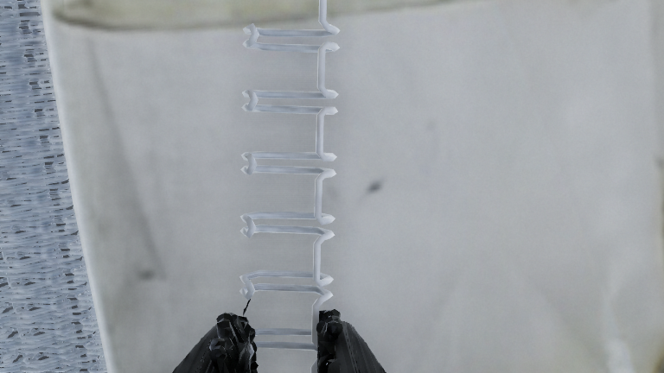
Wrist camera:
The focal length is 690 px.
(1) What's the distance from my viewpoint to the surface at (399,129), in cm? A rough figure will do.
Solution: 13 centimetres
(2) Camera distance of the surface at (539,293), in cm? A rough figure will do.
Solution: 14 centimetres
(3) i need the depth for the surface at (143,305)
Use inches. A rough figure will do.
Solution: 5 inches
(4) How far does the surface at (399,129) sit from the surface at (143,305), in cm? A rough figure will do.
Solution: 6 centimetres
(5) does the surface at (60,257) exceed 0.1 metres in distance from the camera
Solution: yes
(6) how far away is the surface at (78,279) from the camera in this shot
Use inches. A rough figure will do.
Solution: 9 inches
